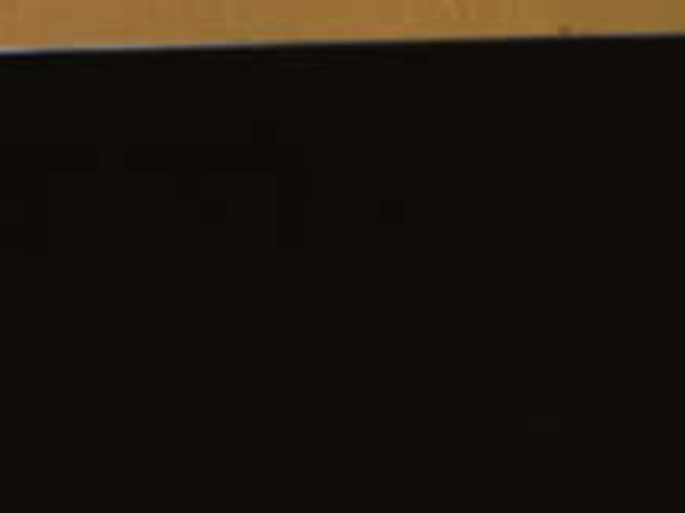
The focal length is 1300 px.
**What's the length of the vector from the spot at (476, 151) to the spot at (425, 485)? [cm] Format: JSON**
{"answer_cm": 3}

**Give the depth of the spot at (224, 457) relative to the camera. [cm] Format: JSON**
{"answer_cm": 11}

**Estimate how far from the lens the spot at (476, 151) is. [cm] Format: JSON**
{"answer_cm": 11}

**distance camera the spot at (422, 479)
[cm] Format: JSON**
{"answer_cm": 12}

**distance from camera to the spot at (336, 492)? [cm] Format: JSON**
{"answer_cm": 12}

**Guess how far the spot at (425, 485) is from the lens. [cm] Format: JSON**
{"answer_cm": 12}

